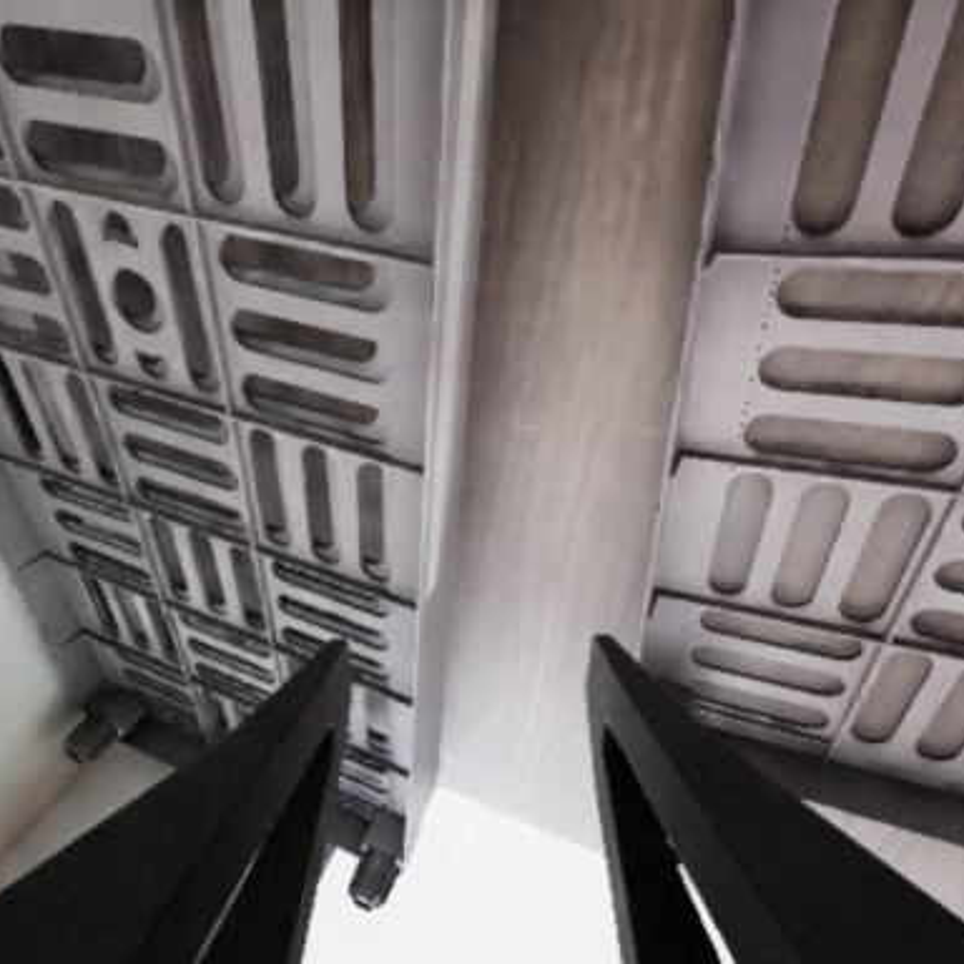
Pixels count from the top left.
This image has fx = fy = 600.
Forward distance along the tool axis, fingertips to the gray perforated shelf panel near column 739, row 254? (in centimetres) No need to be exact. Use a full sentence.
Only counting the approach direction, the gray perforated shelf panel near column 739, row 254 is forward of the fingertip plane by 7 cm.
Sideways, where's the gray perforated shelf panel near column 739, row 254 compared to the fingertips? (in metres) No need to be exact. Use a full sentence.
The sideways correction needed to align the end effector with the gray perforated shelf panel near column 739, row 254 is 0.06 m to the right.
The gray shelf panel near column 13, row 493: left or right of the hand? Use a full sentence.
Measured against the claw, the gray shelf panel near column 13, row 493 lies left.
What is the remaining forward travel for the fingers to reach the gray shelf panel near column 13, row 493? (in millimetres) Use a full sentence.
The forward distance from the fingertips along the gripper's pointing direction to the gray shelf panel near column 13, row 493 is 139 mm.
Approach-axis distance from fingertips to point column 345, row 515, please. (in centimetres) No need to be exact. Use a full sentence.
Counting only the direction the gripper points, point column 345, row 515 is ahead of the jaw tips by 8 cm.
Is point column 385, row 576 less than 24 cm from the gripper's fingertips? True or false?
True
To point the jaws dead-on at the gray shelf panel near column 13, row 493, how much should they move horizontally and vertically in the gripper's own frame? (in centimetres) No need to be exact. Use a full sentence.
The in-plane displacement from the gripper axis to the gray shelf panel near column 13, row 493 amounts to 20 cm to the left and 5 cm down.
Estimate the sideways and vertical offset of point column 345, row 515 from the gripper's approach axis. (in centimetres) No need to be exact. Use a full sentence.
To line the gripper up with point column 345, row 515 in its own frame, it should move 4 cm to the left and 2 cm down.
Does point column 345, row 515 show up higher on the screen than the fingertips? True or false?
True.
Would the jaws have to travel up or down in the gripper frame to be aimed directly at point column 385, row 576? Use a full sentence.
For pointing at point column 385, row 576, the required vertical shift in the end effector's frame is down.
